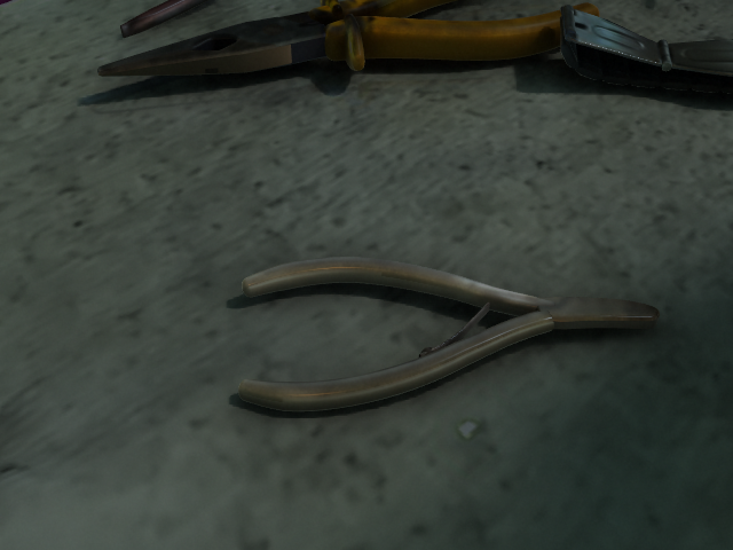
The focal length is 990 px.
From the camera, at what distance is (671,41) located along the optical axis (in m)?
0.335

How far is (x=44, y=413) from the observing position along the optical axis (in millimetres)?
215

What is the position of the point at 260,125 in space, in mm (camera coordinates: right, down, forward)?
(-32, -45, 298)

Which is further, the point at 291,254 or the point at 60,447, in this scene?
the point at 291,254

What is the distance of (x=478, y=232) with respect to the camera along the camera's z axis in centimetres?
26.2

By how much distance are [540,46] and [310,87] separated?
0.249 feet

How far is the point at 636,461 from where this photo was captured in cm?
20.8

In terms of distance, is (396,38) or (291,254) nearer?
(291,254)

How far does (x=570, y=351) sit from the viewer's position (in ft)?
0.761

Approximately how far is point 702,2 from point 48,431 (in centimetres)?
27.1

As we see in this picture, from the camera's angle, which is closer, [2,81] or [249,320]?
[249,320]

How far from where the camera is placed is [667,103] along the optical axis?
1.011 ft

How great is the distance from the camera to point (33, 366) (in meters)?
0.227

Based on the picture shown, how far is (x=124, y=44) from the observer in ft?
1.091

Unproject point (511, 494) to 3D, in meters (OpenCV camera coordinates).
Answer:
(0.030, 0.045, 0.202)

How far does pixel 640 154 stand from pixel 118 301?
154mm

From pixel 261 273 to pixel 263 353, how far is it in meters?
0.022
